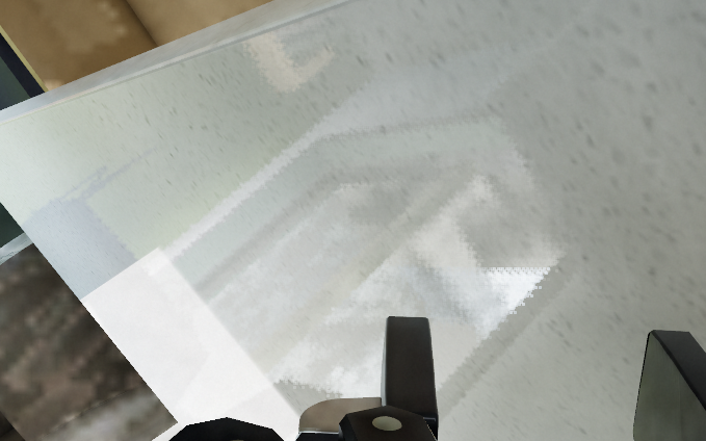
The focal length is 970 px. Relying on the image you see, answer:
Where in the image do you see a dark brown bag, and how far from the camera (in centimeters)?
(70, 418), 102.2 centimeters

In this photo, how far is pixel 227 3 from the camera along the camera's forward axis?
716 mm

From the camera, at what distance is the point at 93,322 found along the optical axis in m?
1.043

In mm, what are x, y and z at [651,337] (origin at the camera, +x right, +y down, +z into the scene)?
(51, 20, 163)

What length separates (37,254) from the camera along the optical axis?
1.014m

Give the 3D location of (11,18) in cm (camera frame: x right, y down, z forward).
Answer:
(-26.8, -15.9, 78.4)

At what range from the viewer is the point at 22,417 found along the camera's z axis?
3.271ft

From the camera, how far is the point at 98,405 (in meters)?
1.041

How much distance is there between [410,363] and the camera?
146 mm

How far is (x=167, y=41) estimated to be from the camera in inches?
32.53

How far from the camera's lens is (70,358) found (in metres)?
1.024
